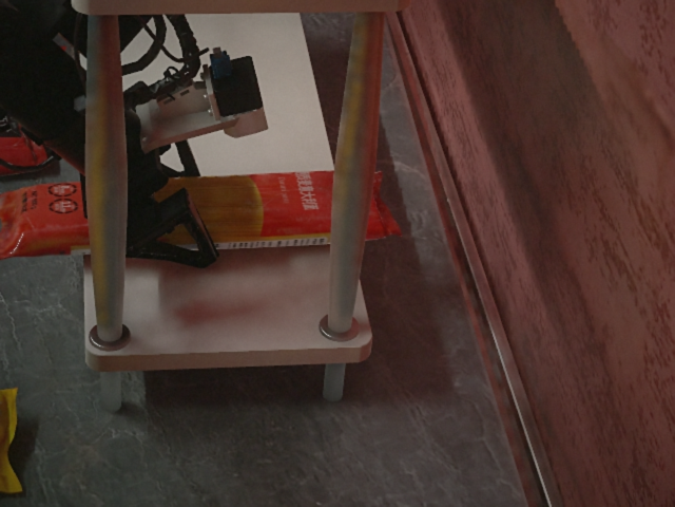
- the surface at (543, 483) camera distance: 1130 millimetres.
- distance from camera to the surface at (304, 430): 1133 millimetres.
- viewer distance to the surface at (270, 397): 1157 millimetres.
- the surface at (205, 463) observed depth: 1102 millimetres.
- line length the surface at (545, 474) to the surface at (304, 430): 175 millimetres.
- distance from camera to the surface at (232, 275): 1159 millimetres.
- the surface at (262, 448) distance from lens: 1117 millimetres.
